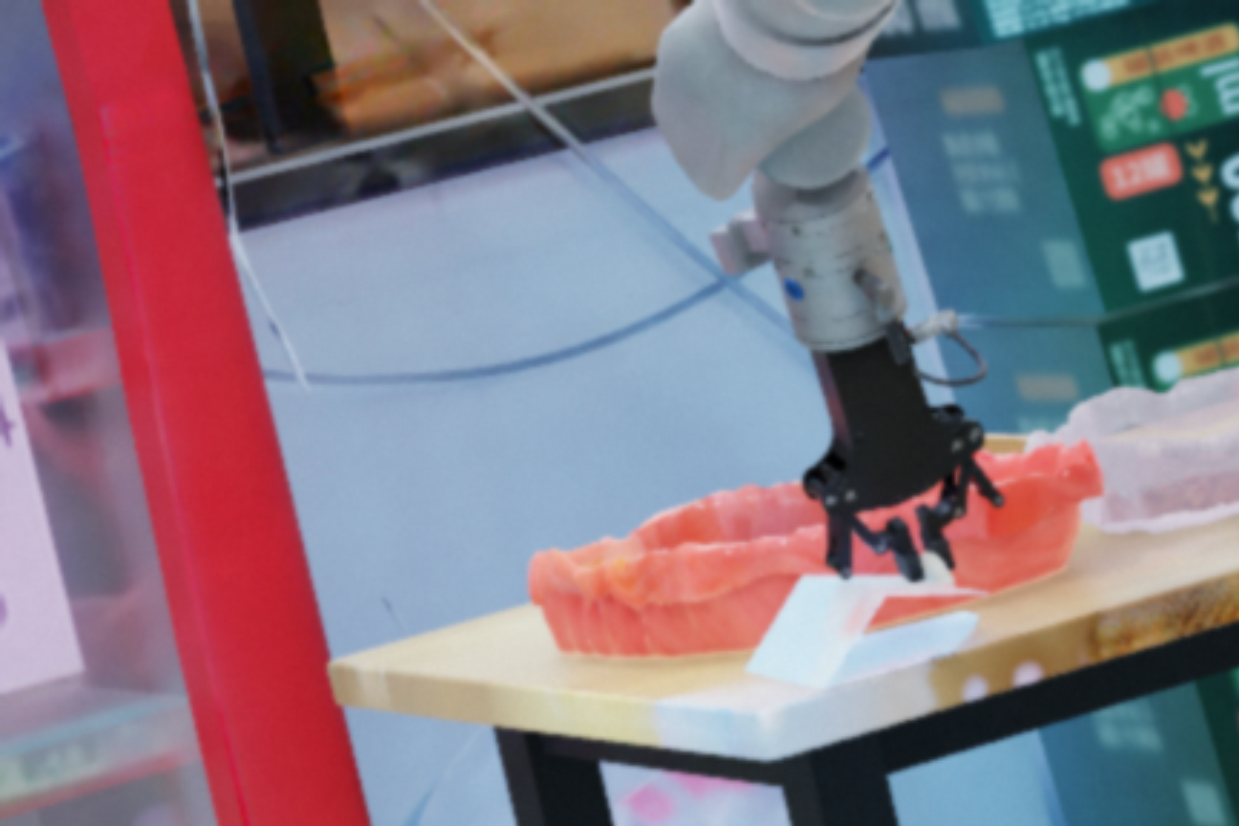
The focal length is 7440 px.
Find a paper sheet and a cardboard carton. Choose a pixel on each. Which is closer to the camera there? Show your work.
Paper sheet: at (813, 626), depth ≈ 368.2 cm
Cardboard carton: at (1111, 119), depth ≈ 519.6 cm
Depths: 368.2 < 519.6
Closer: paper sheet
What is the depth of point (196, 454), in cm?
454.6
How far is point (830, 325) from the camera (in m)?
3.592
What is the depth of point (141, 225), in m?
4.524
